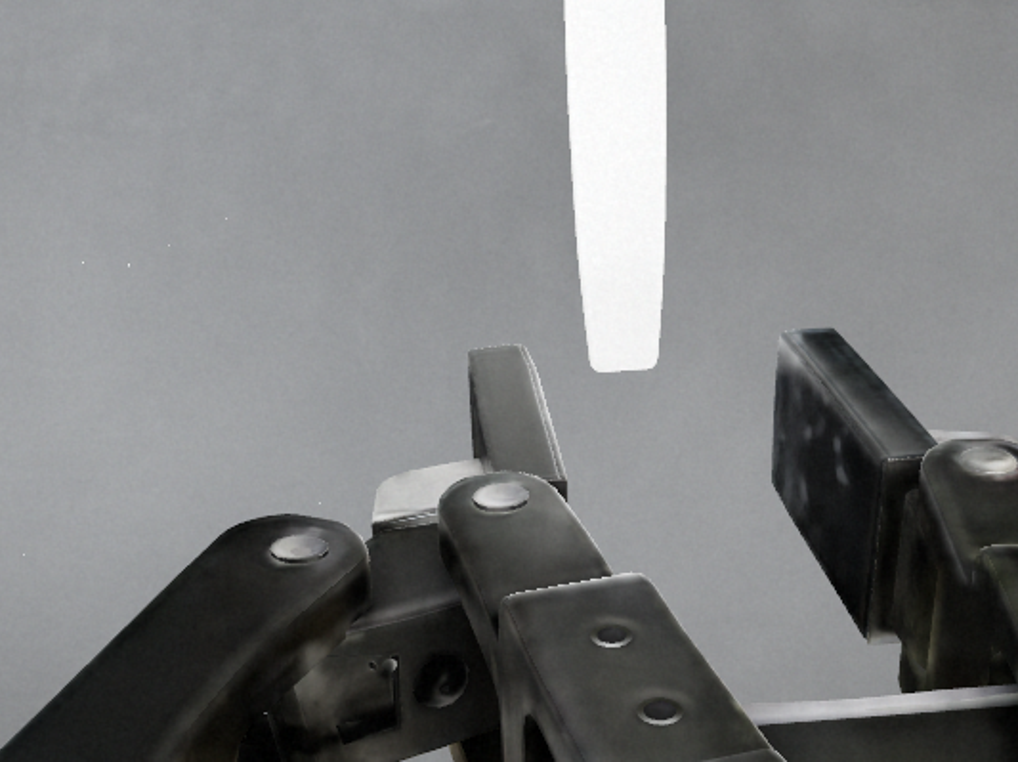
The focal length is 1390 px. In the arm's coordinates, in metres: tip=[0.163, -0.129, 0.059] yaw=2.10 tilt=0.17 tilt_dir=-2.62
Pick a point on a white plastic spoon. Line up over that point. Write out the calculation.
White plastic spoon: at (614, 88)
Spot straight below the gripper: (520, 255)
Offset right in the image: about 0.001 m
Offset up in the image: about 0.039 m
Image right, in the arm's axes = (cos(yaw), sin(yaw)) = (cos(2.10), sin(2.10)) = (-0.505, 0.863)
Image up, in the arm's axes = (-sin(yaw), cos(yaw)) = (-0.863, -0.505)
Move = offset right * image right + offset up * image up = 0.001 * (-0.505, 0.863) + 0.039 * (-0.863, -0.505) = (-0.034, -0.019) m
Goal = tip + move = (0.163, -0.129) + (-0.034, -0.019) = (0.129, -0.148) m
Length of the move = sqrt((-0.034)^2 + (-0.019)^2) = 0.039 m
Lined up before the move (within 0.02 m)? 0.039 >= 0.02, so no
